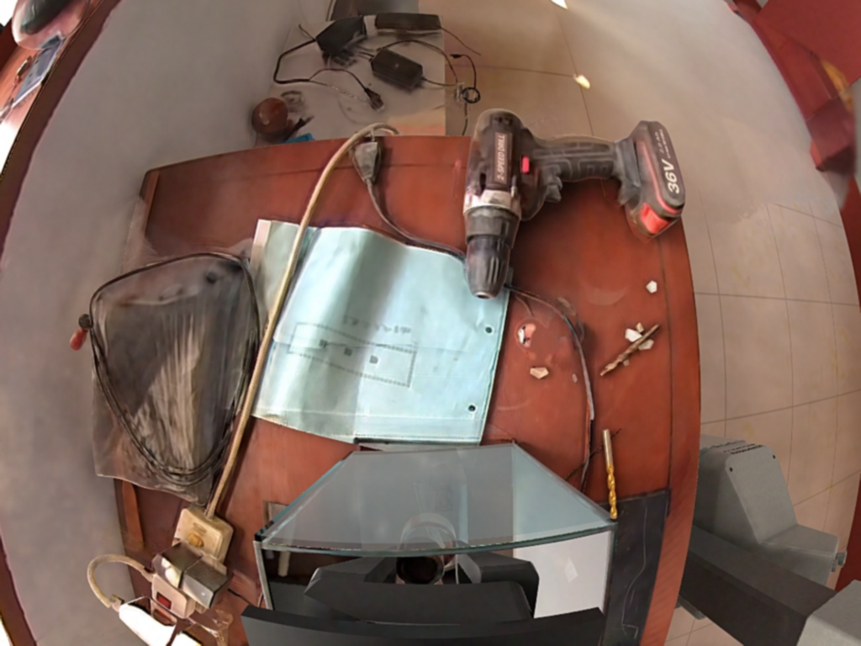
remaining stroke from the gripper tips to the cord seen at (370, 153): 0.159 meters.
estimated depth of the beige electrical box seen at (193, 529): 0.283 meters.
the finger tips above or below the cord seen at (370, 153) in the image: Below.
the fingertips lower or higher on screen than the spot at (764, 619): Higher.
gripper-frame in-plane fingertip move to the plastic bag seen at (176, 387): 0.238 meters to the left; 0.069 meters up.
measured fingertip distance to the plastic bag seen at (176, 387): 0.275 meters.
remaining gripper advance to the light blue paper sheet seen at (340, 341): 0.149 meters.
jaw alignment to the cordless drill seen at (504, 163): 0.067 meters to the right; 0.269 meters up.
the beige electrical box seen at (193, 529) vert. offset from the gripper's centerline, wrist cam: 0.075 meters down.
